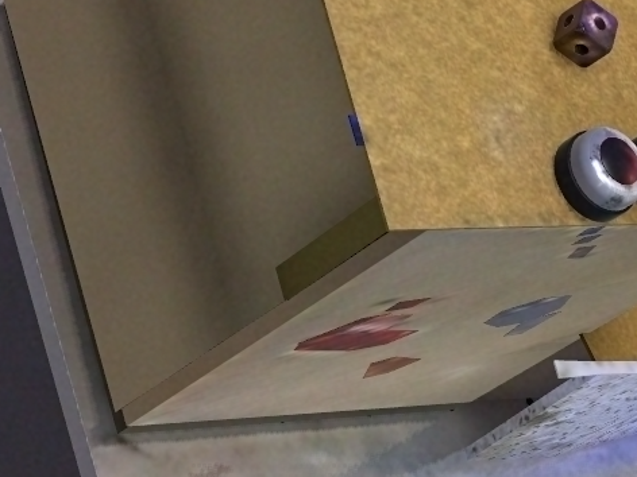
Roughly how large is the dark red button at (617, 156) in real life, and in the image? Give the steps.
Actual size ≈ 3.9 cm
Edge pixels: (608, 138), (631, 184)
Apparent size = √((631 - 608)² + (184 - 138)²) = 51 px
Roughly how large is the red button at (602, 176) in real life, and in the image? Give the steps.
Actual size ≈ 7.0 cm
Edge pixels: (574, 134), (626, 211)
Apparent size = √((626 - 574)² + (211 - 134)²) = 93 px
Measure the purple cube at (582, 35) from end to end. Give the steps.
Actual size ≈ 4.7 cm
Edge pixels: (567, 57), (603, 8)
Apparent size = √((603 - 567)² + (57 - 8)²) = 61 px
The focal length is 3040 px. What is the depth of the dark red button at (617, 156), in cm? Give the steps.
Depth = focal length × actual size / apparent size = 3040 × 3.9 / 51 = 232.5 cm
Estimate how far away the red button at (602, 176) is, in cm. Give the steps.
Depth = focal length × actual size / apparent size = 3040 × 7.0 / 93 = 228.8 cm
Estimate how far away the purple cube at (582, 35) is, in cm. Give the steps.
Depth = focal length × actual size / apparent size = 3040 × 4.7 / 61 = 234.2 cm
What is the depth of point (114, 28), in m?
2.474
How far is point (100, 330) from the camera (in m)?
2.489
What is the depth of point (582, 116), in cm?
234.2
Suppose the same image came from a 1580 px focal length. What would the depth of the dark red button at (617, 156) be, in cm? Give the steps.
Depth = focal length × actual size / apparent size = 1580 × 3.9 / 51 = 120.8 cm
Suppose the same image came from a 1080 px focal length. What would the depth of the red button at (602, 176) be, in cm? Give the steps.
Depth = focal length × actual size / apparent size = 1080 × 7.0 / 93 = 81.3 cm
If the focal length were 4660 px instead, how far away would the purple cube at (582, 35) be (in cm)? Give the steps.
Depth = focal length × actual size / apparent size = 4660 × 4.7 / 61 = 359.0 cm
